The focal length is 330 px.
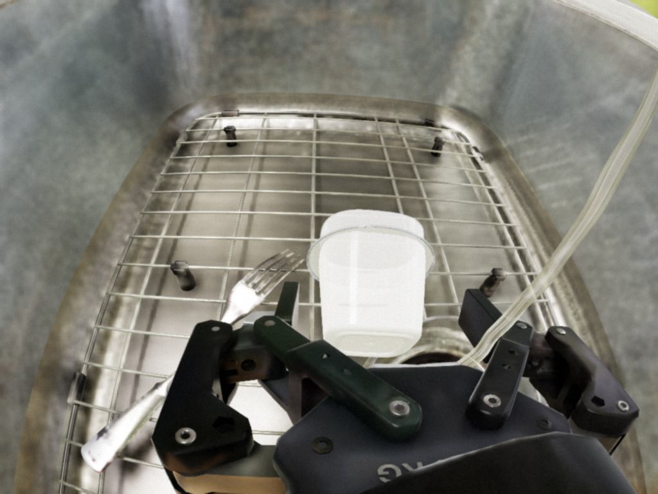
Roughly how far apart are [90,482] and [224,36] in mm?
428

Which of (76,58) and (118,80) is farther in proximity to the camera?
(118,80)

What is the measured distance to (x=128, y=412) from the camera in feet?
0.46

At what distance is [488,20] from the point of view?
286 millimetres

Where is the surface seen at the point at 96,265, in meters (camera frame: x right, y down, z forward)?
(-0.176, 0.014, 0.206)

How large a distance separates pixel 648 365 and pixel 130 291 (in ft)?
1.23

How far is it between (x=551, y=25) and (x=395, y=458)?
37.0 cm

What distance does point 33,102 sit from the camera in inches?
5.15

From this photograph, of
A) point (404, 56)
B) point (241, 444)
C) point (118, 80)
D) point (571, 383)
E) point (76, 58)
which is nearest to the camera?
point (241, 444)

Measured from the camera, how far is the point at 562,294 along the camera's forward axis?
0.734 feet

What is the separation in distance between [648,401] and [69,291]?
39.6cm

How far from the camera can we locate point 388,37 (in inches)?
12.58

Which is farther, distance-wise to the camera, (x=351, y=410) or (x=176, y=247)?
(x=176, y=247)

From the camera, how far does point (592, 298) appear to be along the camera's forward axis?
0.20 meters

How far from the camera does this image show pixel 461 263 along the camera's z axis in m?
0.27

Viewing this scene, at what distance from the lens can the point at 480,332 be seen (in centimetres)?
13.7

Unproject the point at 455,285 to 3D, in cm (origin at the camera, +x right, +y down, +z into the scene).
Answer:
(10.4, 3.2, 25.5)

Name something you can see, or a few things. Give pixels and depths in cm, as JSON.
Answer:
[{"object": "metal fork", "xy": [106, 449], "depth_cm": 12.4}, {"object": "sink grid", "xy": [494, 280], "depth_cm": 23.0}, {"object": "translucent plastic cup", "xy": [351, 273], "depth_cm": 15.7}]
